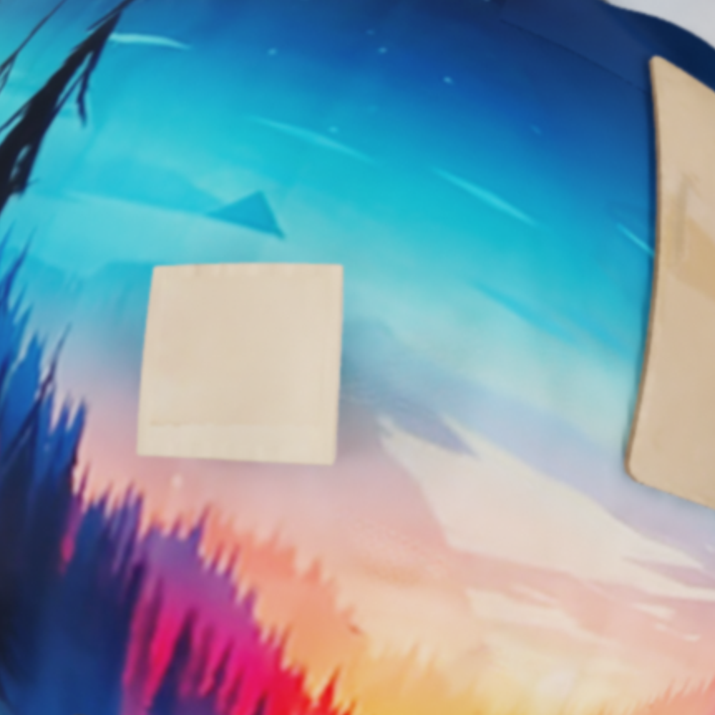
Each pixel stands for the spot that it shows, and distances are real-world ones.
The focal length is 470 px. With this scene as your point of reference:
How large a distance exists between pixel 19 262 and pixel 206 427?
0.542 ft

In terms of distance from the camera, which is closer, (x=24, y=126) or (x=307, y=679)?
(x=307, y=679)

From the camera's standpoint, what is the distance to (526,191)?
0.21 m

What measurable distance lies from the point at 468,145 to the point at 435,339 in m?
0.10

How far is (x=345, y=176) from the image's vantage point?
0.21 meters

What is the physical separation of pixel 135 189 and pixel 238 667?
228 mm

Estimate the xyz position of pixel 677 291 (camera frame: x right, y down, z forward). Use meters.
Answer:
(0.160, -0.042, 0.199)

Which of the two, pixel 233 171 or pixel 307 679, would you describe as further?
pixel 233 171

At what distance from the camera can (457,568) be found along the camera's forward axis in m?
0.18

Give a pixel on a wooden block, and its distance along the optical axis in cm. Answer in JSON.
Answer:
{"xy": [252, 387], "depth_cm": 12.9}

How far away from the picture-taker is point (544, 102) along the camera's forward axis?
22.3 cm

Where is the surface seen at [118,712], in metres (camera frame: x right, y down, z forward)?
(-0.116, 0.164, 0.155)

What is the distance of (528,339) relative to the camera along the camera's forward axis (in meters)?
0.20

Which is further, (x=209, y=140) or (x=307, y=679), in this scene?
(x=209, y=140)

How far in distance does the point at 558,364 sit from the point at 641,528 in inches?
3.46

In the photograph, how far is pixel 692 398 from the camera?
0.623 feet

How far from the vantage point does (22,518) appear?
17.2 cm

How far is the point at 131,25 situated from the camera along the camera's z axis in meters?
0.23
